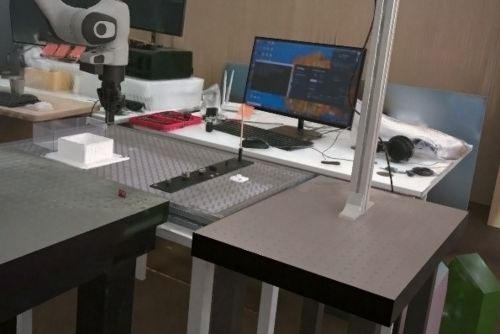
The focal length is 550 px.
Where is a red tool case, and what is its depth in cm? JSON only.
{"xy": [170, 121], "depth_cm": 236.3}
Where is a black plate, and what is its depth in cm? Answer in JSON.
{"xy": [177, 184], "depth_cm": 138.5}
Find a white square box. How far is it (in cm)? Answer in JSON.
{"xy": [86, 152], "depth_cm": 148.1}
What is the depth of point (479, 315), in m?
2.151
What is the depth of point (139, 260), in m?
2.457
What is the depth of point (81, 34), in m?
1.439
